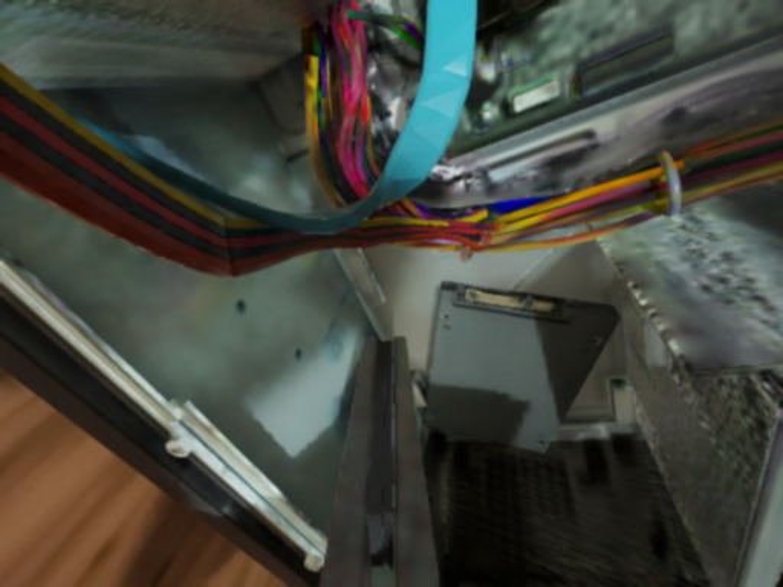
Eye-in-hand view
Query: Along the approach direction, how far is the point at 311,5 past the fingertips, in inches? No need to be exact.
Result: 1 inch
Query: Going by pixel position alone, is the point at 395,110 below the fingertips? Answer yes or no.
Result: no
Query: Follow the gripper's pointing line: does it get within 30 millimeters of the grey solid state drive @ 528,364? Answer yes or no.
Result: no
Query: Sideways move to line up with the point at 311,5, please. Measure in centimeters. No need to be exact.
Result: left 2 centimeters
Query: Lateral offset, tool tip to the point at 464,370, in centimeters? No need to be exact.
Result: right 4 centimeters
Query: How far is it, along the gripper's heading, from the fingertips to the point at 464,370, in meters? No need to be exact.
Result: 0.03 meters
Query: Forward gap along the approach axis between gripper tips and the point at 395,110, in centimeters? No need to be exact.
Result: 5 centimeters
